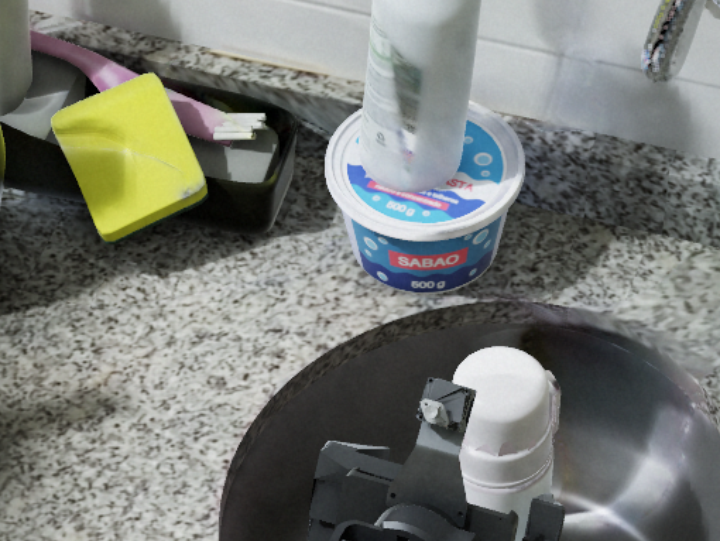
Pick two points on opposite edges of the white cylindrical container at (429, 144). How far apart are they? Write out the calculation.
Actual span ≈ 6.3 cm
Edge pixels: (367, 62), (472, 72)
Span in the image = √((472 - 367)² + (72 - 62)²) = 105 px
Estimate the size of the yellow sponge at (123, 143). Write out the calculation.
Actual span ≈ 9.3 cm
Edge pixels: (101, 92), (159, 223)
Span in the image = √((159 - 101)² + (223 - 92)²) = 143 px
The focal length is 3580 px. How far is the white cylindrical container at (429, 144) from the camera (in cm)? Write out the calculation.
Depth = focal length · actual span / span in the image = 3580 · 6.3 / 105 = 214.8 cm
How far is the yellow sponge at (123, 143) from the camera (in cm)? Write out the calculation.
Depth = focal length · actual span / span in the image = 3580 · 9.3 / 143 = 232.8 cm
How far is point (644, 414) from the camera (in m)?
2.260
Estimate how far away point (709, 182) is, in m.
2.230
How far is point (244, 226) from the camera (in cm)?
224.9
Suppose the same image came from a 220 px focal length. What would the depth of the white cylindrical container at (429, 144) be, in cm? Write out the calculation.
Depth = focal length · actual span / span in the image = 220 · 6.3 / 105 = 13.2 cm
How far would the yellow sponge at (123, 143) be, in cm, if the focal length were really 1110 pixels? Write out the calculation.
Depth = focal length · actual span / span in the image = 1110 · 9.3 / 143 = 72.2 cm
